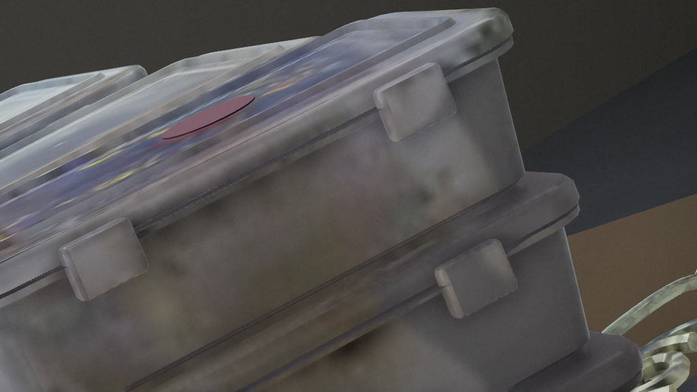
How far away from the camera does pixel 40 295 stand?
46.0cm

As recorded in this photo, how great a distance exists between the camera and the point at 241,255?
0.473m

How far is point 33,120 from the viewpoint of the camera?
611 millimetres

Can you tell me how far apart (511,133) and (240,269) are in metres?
0.056

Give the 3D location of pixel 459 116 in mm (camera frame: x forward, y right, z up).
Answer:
(487, 19, 14)

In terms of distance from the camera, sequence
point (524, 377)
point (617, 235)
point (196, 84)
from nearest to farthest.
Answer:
1. point (524, 377)
2. point (196, 84)
3. point (617, 235)

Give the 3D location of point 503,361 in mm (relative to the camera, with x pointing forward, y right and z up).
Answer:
(492, 27, -29)

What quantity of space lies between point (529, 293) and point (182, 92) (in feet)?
0.367

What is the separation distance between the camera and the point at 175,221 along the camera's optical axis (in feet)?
1.534

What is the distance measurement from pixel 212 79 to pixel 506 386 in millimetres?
114

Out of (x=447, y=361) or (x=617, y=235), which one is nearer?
(x=447, y=361)

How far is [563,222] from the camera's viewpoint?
0.490 m

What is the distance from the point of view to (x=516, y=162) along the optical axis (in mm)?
494

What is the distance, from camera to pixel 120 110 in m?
0.588

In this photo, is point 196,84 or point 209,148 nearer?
point 209,148

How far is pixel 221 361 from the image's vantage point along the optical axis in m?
0.469

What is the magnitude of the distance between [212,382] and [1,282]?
0.130 feet

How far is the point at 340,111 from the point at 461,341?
1.86 inches

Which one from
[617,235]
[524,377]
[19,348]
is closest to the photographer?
[19,348]

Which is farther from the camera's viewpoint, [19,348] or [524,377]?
[524,377]

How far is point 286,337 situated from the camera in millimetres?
470

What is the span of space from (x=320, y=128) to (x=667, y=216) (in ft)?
6.054

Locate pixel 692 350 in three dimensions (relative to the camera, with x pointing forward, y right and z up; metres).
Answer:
(0.807, 0.100, -0.045)
